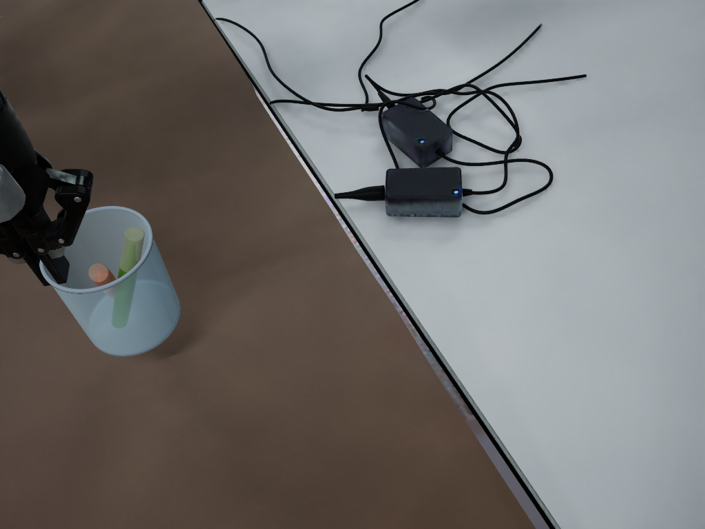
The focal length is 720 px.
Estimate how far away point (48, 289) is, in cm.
73.7
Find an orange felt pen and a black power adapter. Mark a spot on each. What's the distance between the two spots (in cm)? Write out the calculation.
Orange felt pen: at (96, 273), depth: about 53.0 cm
Black power adapter: at (427, 130), depth: about 80.7 cm
Offset in the image plane: about 31.4 cm
Depth offset = 80.7 - 53.0 = 27.7 cm
Straight-line distance = sqrt(offset in the image plane^2 + depth offset^2) = sqrt(31.4^2 + 27.7^2) = 41.9 cm
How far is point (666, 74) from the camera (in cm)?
88.7
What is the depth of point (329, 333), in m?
0.672
